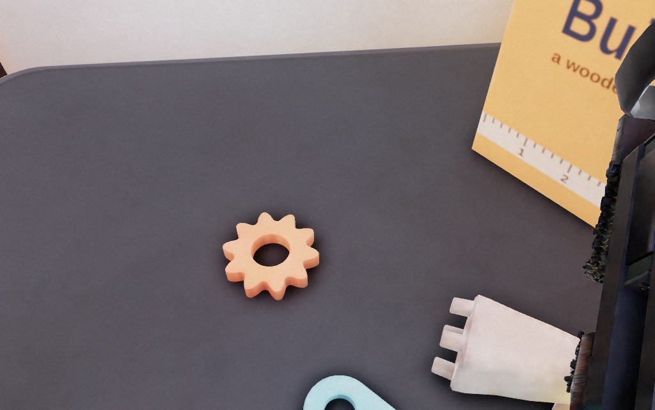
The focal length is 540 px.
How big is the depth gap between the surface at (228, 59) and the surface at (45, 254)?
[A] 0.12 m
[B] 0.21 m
A
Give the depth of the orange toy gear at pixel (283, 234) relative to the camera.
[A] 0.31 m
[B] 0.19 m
A
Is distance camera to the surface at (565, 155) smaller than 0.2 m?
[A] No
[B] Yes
A
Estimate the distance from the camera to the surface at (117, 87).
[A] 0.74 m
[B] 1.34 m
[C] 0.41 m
C
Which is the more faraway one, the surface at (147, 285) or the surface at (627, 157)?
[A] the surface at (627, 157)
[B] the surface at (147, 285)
B
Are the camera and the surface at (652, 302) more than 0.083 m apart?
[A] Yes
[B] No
A
